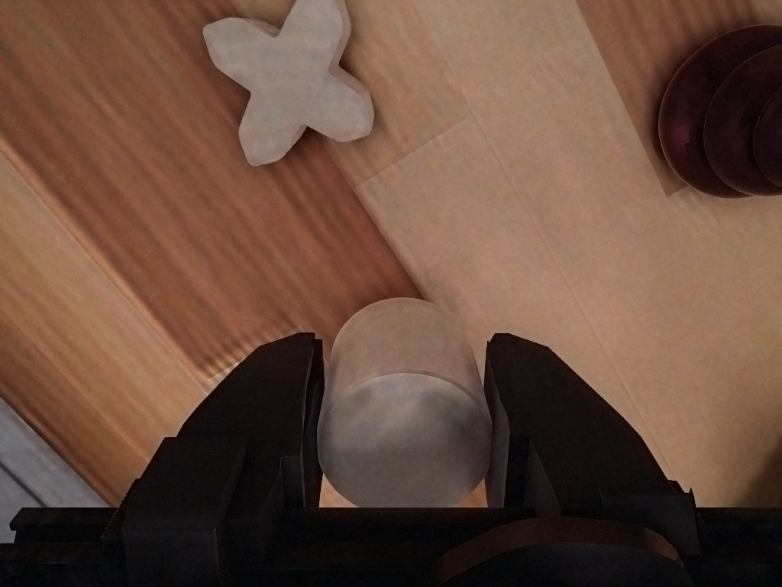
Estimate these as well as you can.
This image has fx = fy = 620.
* **tool-frame up/down offset to the pale cross-shaped block at pixel x=295, y=89:** 52 mm up
* **the pale cross-shaped block at pixel x=295, y=89 lateral displacement from the jaws:** 19 mm left
